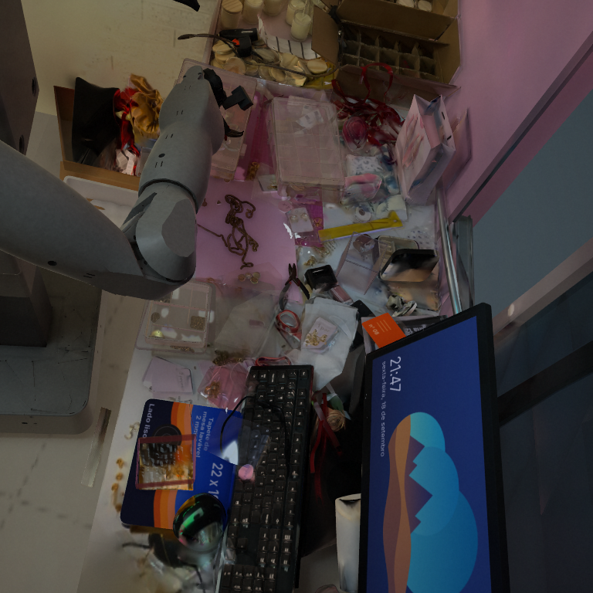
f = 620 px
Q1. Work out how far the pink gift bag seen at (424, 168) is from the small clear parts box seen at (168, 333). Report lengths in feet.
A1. approx. 2.2 ft

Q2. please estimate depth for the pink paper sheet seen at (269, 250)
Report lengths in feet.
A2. approx. 4.5 ft

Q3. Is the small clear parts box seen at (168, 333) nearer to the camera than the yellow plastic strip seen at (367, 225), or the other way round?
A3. the small clear parts box

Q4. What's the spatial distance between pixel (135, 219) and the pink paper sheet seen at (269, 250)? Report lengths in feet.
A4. approx. 1.7 ft

